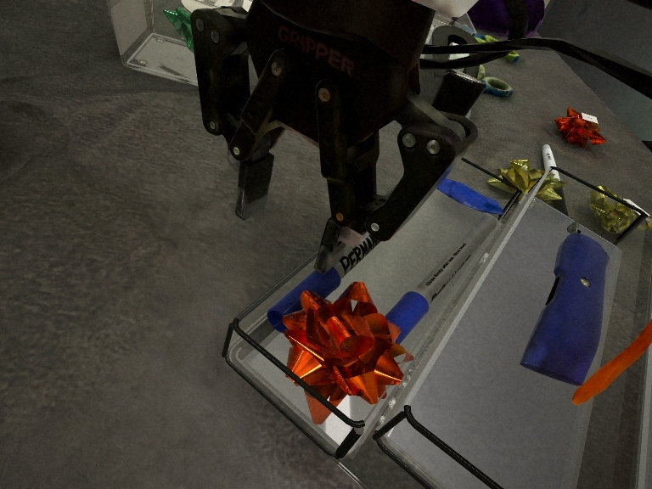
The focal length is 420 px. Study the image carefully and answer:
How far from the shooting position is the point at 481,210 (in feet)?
1.119

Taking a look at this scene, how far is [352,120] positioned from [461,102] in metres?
0.287

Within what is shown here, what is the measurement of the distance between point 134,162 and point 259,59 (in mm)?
151

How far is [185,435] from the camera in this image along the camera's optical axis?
0.186 meters

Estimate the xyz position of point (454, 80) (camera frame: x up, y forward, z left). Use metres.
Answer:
(0.157, 0.400, -0.123)

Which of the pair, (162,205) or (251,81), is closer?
(162,205)

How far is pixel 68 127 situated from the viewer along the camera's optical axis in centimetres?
29.7

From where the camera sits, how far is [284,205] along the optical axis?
1.002 ft

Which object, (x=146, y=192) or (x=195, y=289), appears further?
(x=146, y=192)

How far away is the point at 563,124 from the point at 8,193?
1.916 ft

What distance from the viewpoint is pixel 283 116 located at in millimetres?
193

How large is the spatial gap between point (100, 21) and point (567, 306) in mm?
475

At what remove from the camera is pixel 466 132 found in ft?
0.542

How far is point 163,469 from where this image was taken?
174 millimetres

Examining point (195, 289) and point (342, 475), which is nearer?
point (342, 475)

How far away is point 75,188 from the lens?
0.262 meters

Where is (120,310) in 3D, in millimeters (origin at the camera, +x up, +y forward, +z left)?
(-34, 216, 106)
